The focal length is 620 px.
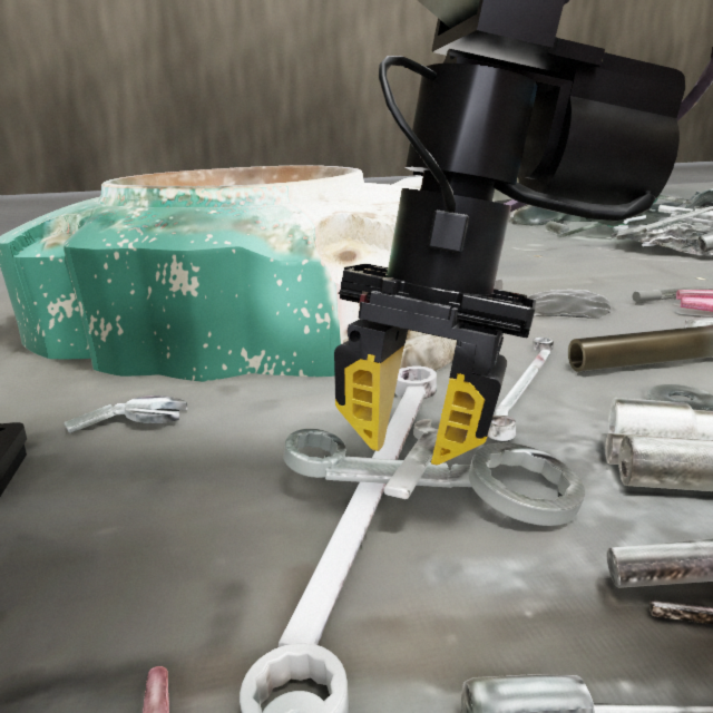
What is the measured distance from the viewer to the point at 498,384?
0.302m

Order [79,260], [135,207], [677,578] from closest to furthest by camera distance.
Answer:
[677,578], [79,260], [135,207]

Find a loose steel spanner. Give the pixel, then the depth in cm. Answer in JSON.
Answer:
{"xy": [426, 448], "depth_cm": 39.1}

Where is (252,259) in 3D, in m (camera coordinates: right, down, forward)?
(-0.089, -0.083, 0.529)

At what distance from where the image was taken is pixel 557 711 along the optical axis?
0.211 m

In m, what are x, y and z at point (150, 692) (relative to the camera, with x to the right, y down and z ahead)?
(-0.077, 0.125, 0.232)

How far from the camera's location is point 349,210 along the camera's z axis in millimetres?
578

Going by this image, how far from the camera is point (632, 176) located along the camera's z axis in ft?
1.001

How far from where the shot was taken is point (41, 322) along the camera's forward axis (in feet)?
2.035

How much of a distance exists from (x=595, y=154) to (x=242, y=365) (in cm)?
36.4

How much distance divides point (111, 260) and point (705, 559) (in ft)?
1.579

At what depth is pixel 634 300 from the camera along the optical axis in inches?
29.69

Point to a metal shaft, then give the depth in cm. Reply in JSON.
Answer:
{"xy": [663, 572], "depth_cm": 27.6}

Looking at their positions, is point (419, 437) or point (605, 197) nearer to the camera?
point (605, 197)

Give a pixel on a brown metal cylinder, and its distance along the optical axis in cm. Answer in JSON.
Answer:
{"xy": [611, 345], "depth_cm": 54.0}

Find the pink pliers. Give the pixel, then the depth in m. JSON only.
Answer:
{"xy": [686, 299], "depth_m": 0.702}

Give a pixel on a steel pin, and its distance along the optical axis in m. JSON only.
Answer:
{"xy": [677, 455], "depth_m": 0.357}

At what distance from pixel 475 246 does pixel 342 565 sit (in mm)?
167

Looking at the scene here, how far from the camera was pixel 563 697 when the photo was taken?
21.3 centimetres

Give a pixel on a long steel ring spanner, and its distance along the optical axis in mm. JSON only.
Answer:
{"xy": [326, 583], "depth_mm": 290}

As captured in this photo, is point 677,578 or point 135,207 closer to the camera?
point 677,578

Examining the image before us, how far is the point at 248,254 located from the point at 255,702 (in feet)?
1.233

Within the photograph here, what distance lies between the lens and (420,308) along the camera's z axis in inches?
11.95
